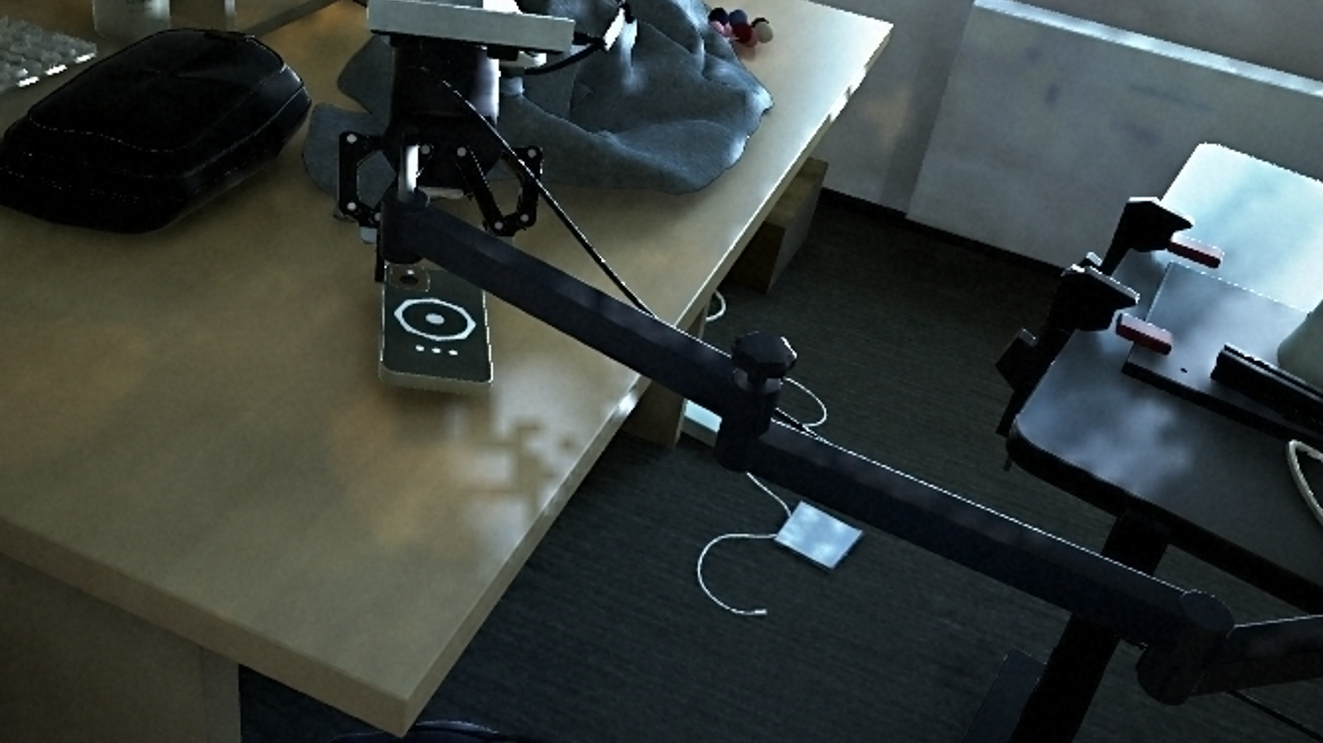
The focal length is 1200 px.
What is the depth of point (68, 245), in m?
0.883
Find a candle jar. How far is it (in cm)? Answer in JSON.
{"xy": [123, 4], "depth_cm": 112.3}
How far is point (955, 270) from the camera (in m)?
2.555
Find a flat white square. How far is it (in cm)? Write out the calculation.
Location: (799, 535)
Endpoints: (786, 520), (847, 553)
Apparent span = √((847 - 786)² + (553 - 520)²) = 69 px
True span ≈ 10.1 cm
Distance = focal length · true span / apparent span = 1200 · 10.1 / 69 = 175.7 cm
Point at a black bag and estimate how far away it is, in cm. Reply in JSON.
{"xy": [111, 119], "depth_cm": 90.9}
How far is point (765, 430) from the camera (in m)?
0.592
